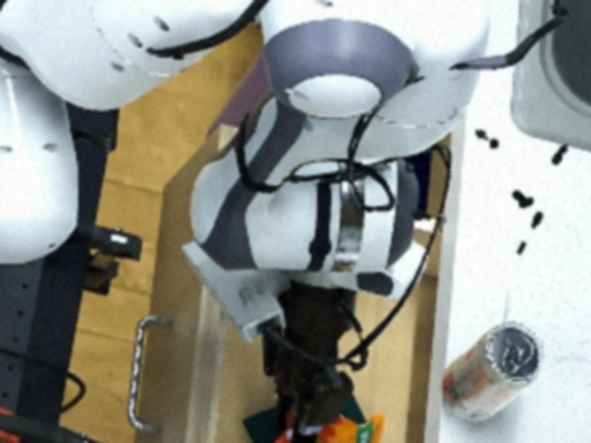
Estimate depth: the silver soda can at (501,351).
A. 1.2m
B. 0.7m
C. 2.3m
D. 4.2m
D
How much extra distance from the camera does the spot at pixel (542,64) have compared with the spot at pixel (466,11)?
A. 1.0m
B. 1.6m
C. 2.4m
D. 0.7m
D
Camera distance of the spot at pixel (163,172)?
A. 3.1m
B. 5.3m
B
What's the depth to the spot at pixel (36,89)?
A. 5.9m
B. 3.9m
B
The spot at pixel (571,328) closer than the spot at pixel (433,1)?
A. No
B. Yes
A
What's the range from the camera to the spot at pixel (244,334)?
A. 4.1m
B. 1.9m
A
